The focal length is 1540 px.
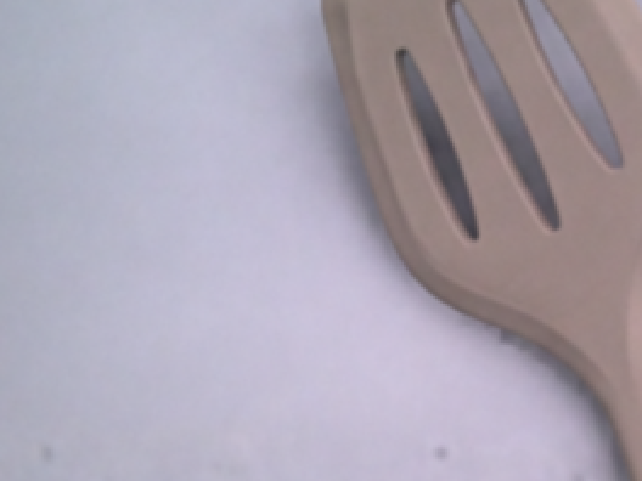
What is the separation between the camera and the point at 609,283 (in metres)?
0.33

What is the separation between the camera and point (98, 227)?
38.1 centimetres

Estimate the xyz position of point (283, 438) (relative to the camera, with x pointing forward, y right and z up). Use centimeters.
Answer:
(35.1, -0.8, -4.5)

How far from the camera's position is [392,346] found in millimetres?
356

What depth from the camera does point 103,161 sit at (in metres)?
0.39

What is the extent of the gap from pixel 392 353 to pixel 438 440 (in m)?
0.02

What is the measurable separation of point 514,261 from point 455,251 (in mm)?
15

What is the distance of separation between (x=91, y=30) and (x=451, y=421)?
141 millimetres

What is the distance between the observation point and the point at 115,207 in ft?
1.25

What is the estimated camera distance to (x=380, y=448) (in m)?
0.35

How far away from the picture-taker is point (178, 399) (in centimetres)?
35.9

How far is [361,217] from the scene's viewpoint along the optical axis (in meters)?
0.37

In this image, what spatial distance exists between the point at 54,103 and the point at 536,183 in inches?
4.86

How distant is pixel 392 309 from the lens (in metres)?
0.36

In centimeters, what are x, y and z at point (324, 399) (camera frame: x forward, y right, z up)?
(35.4, 0.1, -3.6)

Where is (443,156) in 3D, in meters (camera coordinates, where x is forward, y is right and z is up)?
(0.373, 0.030, 0.020)

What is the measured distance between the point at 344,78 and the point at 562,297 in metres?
0.07

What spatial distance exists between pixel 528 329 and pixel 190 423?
0.08 m
